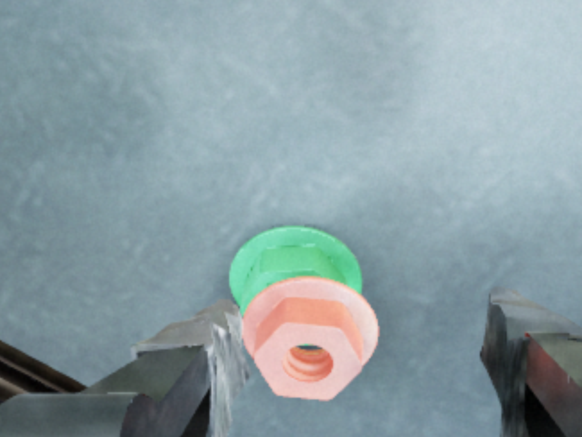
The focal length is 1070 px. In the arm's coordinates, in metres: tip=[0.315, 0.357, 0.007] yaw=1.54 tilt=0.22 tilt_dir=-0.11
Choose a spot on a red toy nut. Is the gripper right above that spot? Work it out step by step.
Red toy nut: pixel (289, 310)
Where the gripper would land: (368, 173)
Offset right in the picture ≈ -0.019 m
Offset up in the picture ≈ -0.025 m
Picture right, in the arm's axes = (cos(yaw), sin(yaw)) = (cos(1.54), sin(1.54)) = (0.031, 1.000)
Picture up, in the arm's axes = (-sin(yaw), cos(yaw)) = (-1.000, 0.031)
Move = offset right × picture right + offset up × picture up = -0.019 × (0.031, 1.000) + (-0.025) × (-1.000, 0.031) = (0.024, -0.020) m
New position = tip + move = (0.315, 0.357) + (0.024, -0.020) = (0.339, 0.337) m
Distance to move = √(0.024² + (-0.020)²) = 0.031 m
Lined up (within 0.02 m)? 0.031 ≥ 0.02, so no
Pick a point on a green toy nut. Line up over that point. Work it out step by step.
Green toy nut: pixel (256, 269)
Where the gripper would land: (368, 173)
Offset right in the picture ≈ -0.027 m
Offset up in the picture ≈ -0.023 m
Picture right, in the arm's axes = (cos(yaw), sin(yaw)) = (cos(1.54), sin(1.54)) = (0.031, 1.000)
Picture up, in the arm's axes = (-sin(yaw), cos(yaw)) = (-1.000, 0.031)
Move = offset right × picture right + offset up × picture up = -0.027 × (0.031, 1.000) + (-0.023) × (-1.000, 0.031) = (0.022, -0.028) m
New position = tip + move = (0.315, 0.357) + (0.022, -0.028) = (0.337, 0.329) m
Distance to move = √(0.022² + (-0.028)²) = 0.036 m
Lined up already (within 0.02 m)? 0.036 ≥ 0.02, so no
